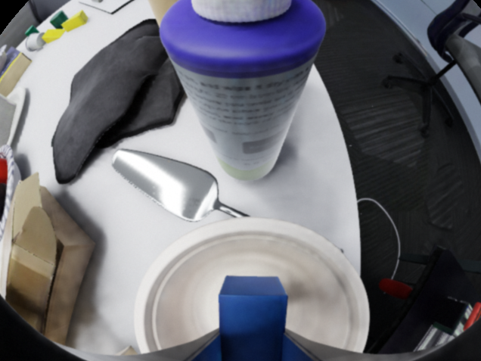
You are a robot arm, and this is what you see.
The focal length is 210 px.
Sideways adjustment for the metal cake server?
left: 2.3 in
Give the lateral move that would center the gripper on the black cloth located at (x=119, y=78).
left: 5.1 in
how far in front of the tool tip is the metal cake server, along the approach
3.8 in
Robot self-check: advance 3 in in gripper direction; still short of the black cloth?
yes
Give the up/down error between the gripper's forward axis and the black cloth, measured in the wrist camera view.
up: 6.5 in
Tool frame: the metal cake server's up/down offset from the tool axis?
up: 1.9 in
